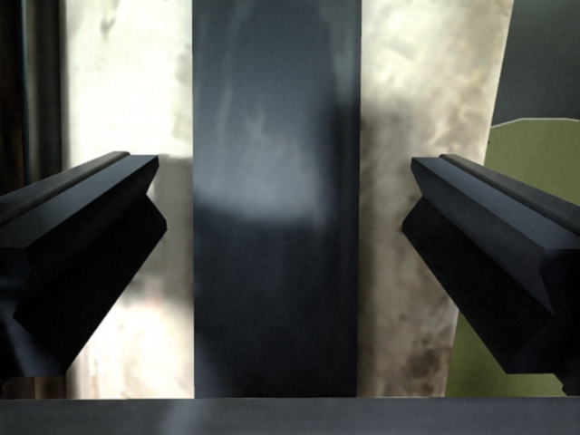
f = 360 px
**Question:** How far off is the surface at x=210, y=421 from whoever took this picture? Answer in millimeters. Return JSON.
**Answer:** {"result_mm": 23}

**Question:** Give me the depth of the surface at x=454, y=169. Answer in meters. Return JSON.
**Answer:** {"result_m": 0.086}

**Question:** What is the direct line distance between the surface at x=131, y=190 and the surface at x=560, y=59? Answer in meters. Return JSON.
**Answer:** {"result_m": 1.215}

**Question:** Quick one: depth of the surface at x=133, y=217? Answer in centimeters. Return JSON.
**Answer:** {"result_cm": 8.9}

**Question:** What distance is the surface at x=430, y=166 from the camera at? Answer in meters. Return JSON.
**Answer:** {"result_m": 0.088}

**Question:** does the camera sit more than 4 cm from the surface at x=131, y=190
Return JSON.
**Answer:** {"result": true}

